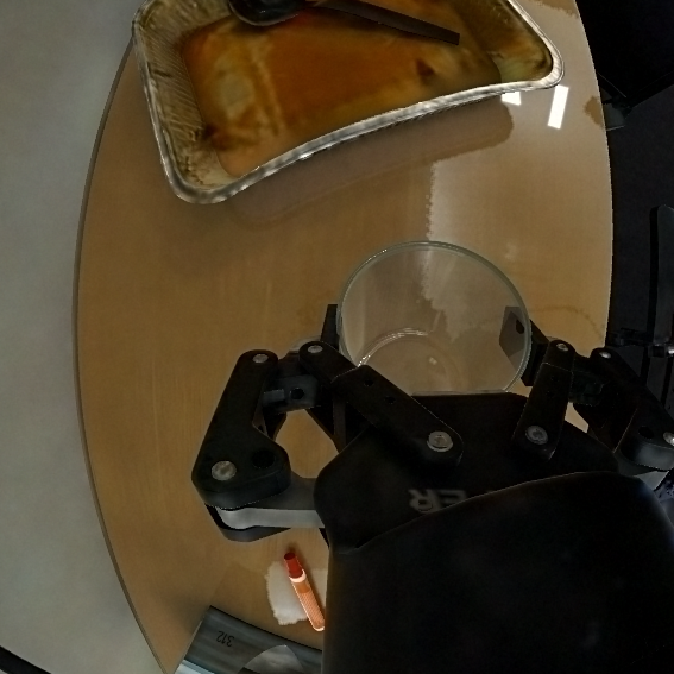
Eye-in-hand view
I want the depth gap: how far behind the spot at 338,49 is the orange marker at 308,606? 6.2 cm
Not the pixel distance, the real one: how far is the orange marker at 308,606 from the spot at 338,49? 56.3 cm
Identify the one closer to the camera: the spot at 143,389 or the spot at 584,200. the spot at 584,200
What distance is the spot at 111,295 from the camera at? 29.1 cm
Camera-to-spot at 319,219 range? 26.7 cm
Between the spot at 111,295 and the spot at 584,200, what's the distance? 46.1 cm
